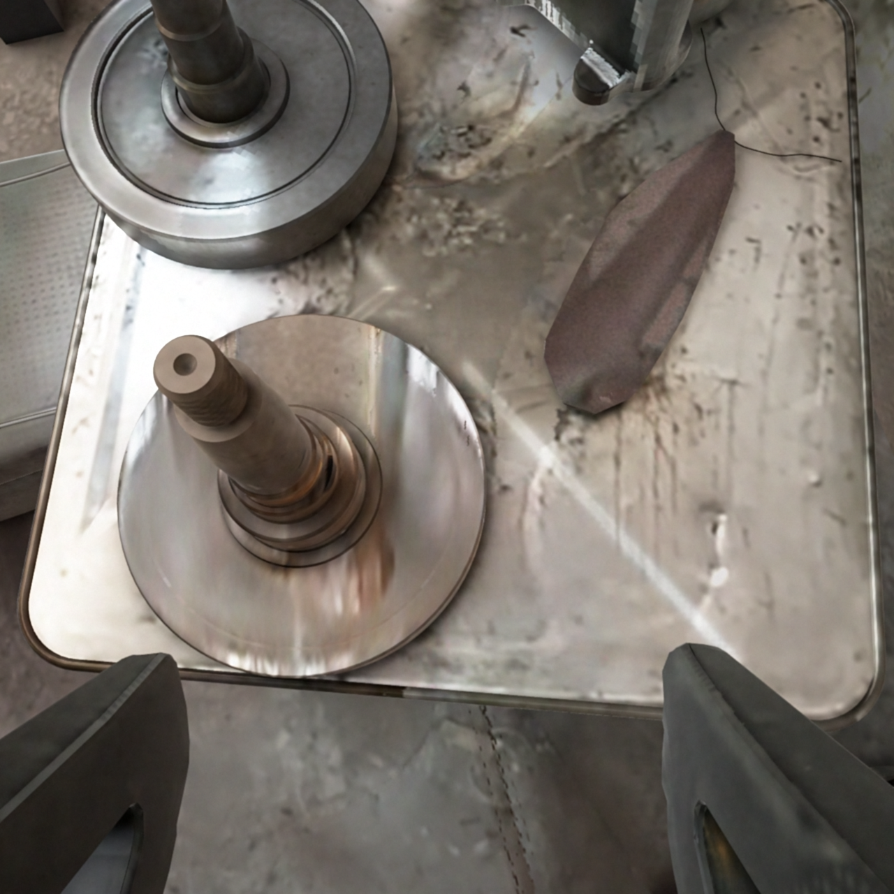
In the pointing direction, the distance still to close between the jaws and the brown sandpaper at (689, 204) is twenty centimetres.
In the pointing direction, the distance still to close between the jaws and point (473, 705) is twenty-eight centimetres.
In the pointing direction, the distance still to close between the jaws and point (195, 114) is twenty centimetres.
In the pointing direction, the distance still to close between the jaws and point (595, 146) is twenty-two centimetres.
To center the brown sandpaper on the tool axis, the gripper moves eight centimetres right and one centimetre up.
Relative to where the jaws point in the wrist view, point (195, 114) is three centimetres up.
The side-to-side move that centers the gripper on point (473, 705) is two centimetres right.
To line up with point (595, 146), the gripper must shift right.
